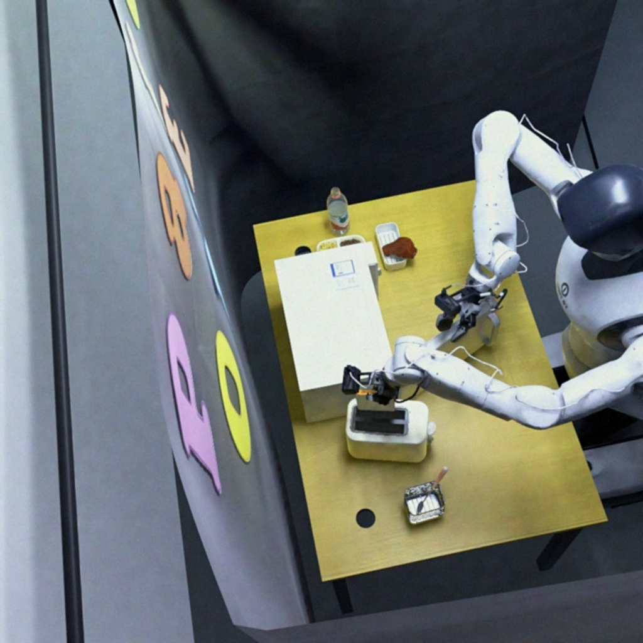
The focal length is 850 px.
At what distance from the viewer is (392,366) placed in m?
2.071

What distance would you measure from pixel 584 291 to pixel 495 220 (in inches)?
11.30

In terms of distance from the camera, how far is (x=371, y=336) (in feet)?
7.702

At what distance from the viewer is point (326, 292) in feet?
7.950

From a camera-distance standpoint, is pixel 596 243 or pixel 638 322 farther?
pixel 638 322

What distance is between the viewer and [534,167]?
215.6 centimetres

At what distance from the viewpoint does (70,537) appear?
1114 mm

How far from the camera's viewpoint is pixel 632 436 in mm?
2977

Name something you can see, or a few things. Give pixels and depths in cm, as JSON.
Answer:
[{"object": "white rectangular dish", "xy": [383, 230], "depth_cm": 278.7}, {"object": "clear water bottle", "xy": [336, 215], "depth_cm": 269.2}]

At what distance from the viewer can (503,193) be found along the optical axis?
215.0cm

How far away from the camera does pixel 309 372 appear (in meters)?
2.312

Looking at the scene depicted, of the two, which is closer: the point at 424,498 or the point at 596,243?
the point at 596,243

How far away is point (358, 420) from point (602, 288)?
2.441 ft

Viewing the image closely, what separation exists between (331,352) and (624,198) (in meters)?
0.908

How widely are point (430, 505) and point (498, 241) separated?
758 millimetres

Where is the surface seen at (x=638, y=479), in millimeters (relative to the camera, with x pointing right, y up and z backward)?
(1029, -512, -2757)

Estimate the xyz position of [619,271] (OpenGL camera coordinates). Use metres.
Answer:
(0.684, 0.115, -1.951)

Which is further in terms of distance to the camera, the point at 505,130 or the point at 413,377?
the point at 505,130
